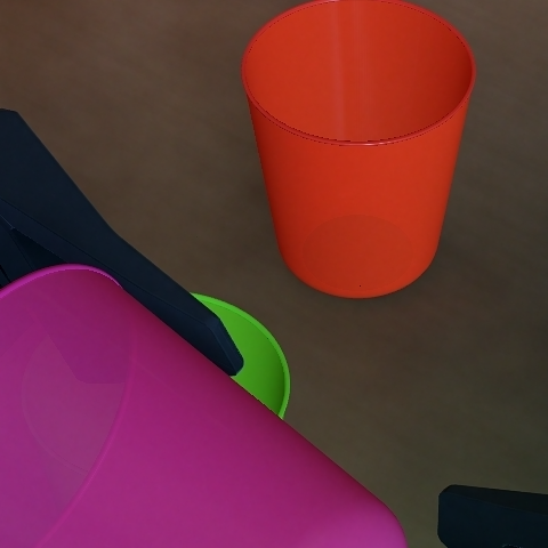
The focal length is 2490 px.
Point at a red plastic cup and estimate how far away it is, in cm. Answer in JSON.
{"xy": [396, 121], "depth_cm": 87.2}
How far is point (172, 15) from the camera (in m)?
0.972
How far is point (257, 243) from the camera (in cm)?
87.9
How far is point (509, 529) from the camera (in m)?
0.465
